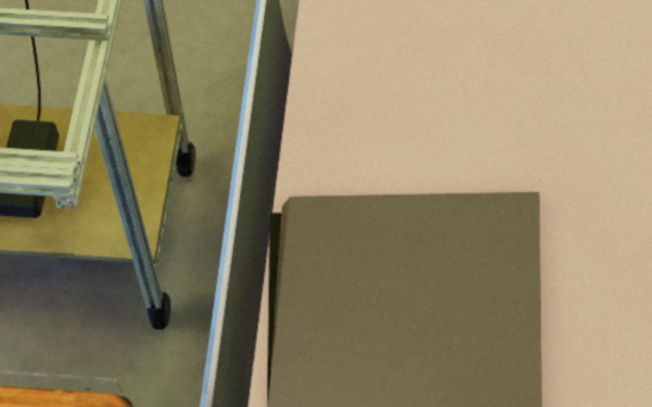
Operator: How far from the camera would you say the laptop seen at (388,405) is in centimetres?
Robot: In this image, the depth of the laptop seen at (388,405) is roughly 96.0 centimeters.
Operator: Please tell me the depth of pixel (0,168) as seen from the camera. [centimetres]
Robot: The z-distance from the camera to pixel (0,168) is 122.1 centimeters.
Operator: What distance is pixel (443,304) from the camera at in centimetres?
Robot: The depth of pixel (443,304) is 100.6 centimeters.
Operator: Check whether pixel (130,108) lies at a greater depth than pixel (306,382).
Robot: Yes
